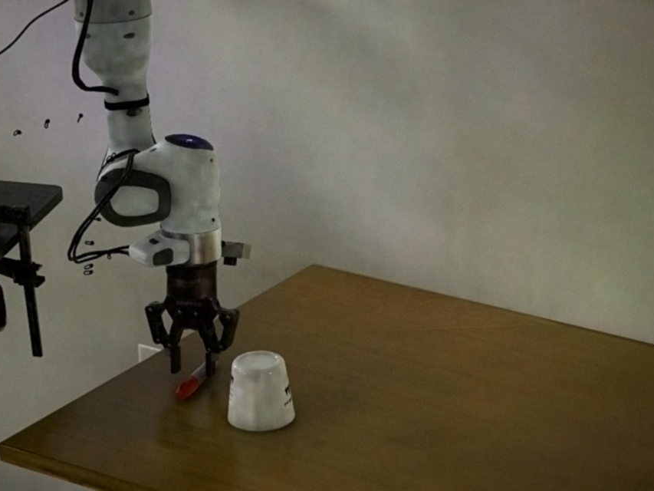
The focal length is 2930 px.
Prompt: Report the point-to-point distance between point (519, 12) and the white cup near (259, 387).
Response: 0.7 meters

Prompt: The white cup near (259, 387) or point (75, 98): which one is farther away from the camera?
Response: point (75, 98)

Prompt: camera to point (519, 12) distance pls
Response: 4.3 meters

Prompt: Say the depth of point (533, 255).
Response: 4.4 meters

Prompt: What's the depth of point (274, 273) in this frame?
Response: 4.8 meters

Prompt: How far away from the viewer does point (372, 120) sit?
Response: 4.5 meters

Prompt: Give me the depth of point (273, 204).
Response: 4.7 meters

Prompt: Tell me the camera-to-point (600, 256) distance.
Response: 4.4 meters

